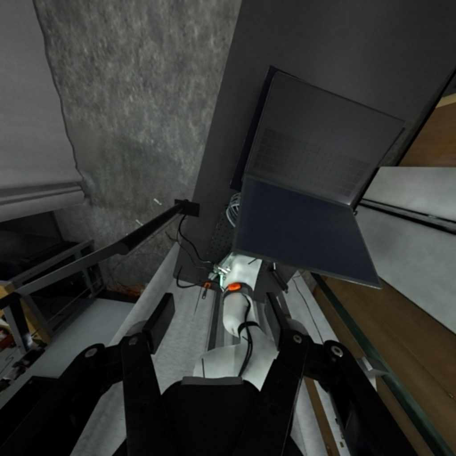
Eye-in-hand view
Query: Relative to my gripper, is the laptop near x=288, y=228 on the left or the right?
Result: right
Query: Distance and direction, both horizontal and vertical, from the gripper's aim to the spot at pixel x=316, y=170? Report lengths in cm. Just the number. Count right and up as positive.
Result: (25.4, 16.4)
Query: how far to strafe and how far to raise or lower to aim at the spot at pixel x=264, y=164
Report lengths in cm. Just the number. Use signs: + is right and up.
Result: (10.8, 17.8)
Query: My hand camera: how far up or down to the laptop near x=288, y=228 from my aim? Report lengths in cm. Just the number. Count up as positive.
Result: 2.1
Query: Along the direction of approach, how far does the laptop near x=288, y=228 lie ahead of the tips? Report lengths in cm. Just the number.
Result: 18.3
Query: Fingertips to the spot at pixel x=384, y=372: how far? Report lengths in cm. Just the number.
Result: 43.9
Query: how far in front of the tool tip is the spot at pixel x=264, y=164, along the approach
Report lengths in cm. Just the number.
Result: 28.0
